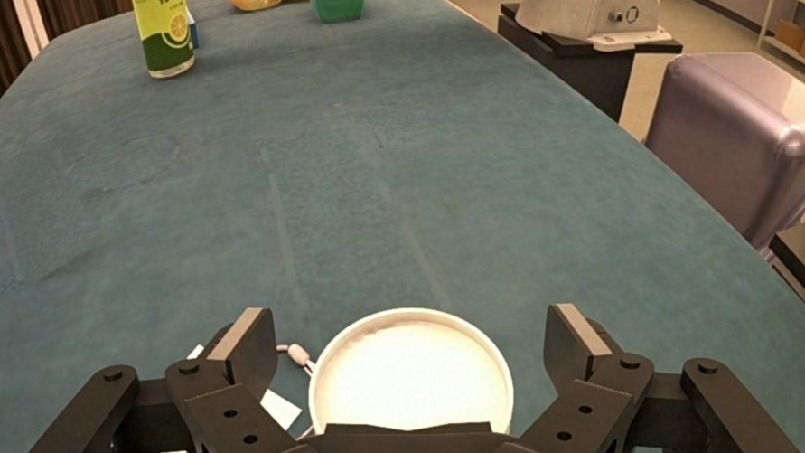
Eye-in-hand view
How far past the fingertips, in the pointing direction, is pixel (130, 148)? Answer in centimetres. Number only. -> 25.0
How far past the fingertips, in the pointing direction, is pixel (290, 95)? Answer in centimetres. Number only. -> 31.8
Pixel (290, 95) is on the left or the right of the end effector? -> left
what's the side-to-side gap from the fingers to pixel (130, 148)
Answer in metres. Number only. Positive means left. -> 0.255
